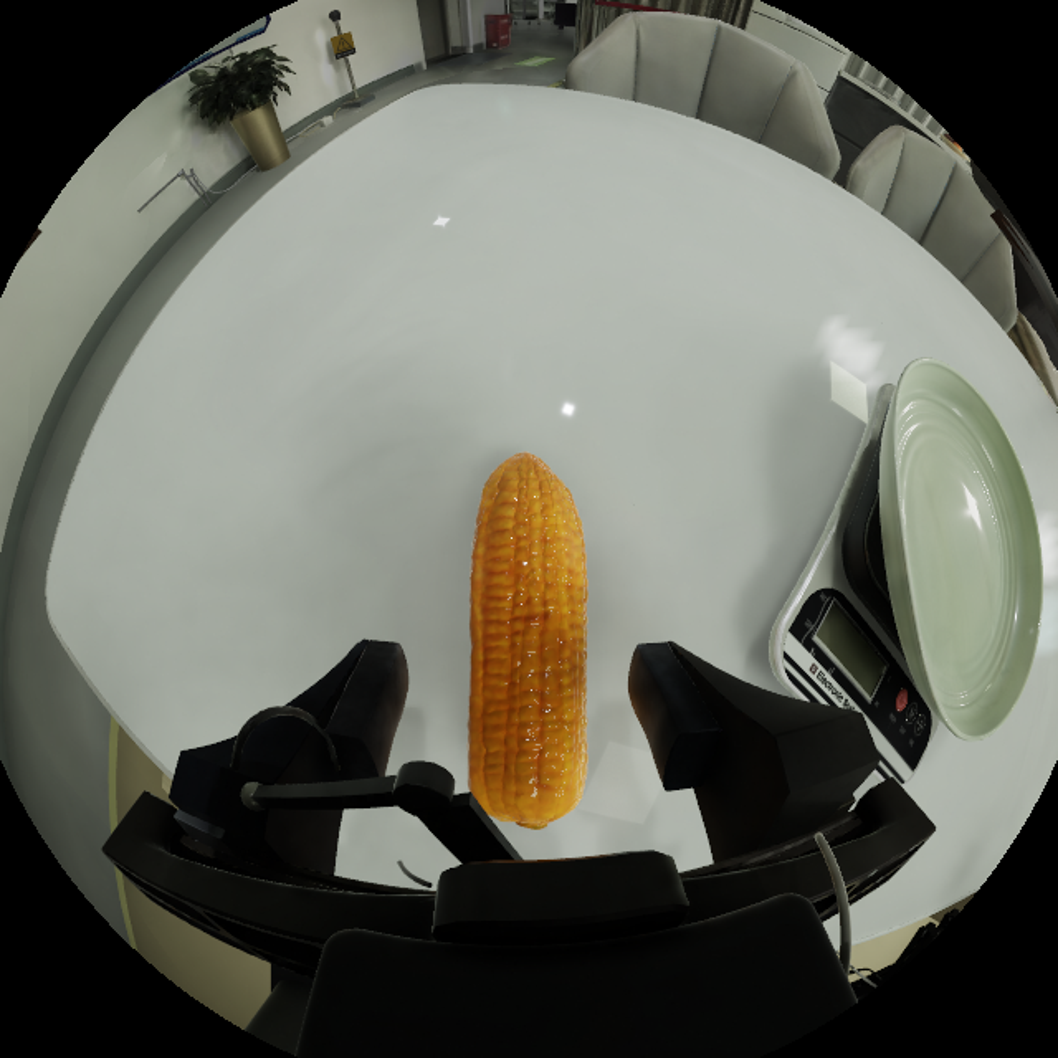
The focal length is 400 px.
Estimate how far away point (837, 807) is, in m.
0.047
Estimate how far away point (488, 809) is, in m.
0.105
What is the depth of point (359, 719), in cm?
7.5
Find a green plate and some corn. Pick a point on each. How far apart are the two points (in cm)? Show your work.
Green plate: at (954, 604), depth ≈ 11.1 cm
Corn: at (549, 681), depth ≈ 11.0 cm
Gap across the image ≈ 20.2 cm
Depth gap = 11.1 − 11.0 = 0.1 cm
Distance = √(gap across the image² + depth gap²) = √(20.2² + 0.1²) = 20.2 cm
